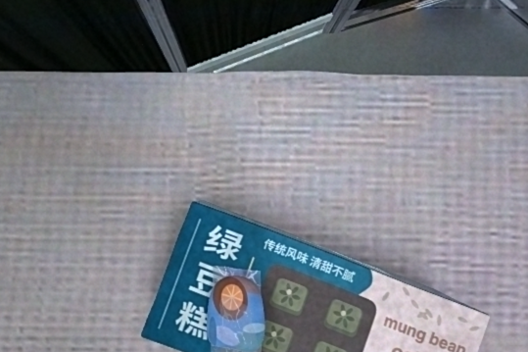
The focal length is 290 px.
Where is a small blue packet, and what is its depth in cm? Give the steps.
Position in the image: (234, 329)
Edge pixels: (206, 317), (264, 321)
Apparent span = sqrt((264 - 206)**2 + (321 - 317)**2) = 58 px
Real span ~ 3.6 cm
Depth = focal length * real span / apparent span = 290 * 3.6 / 58 = 18.0 cm
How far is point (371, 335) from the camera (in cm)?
18.9
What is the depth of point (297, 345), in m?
0.19
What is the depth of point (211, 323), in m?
0.18
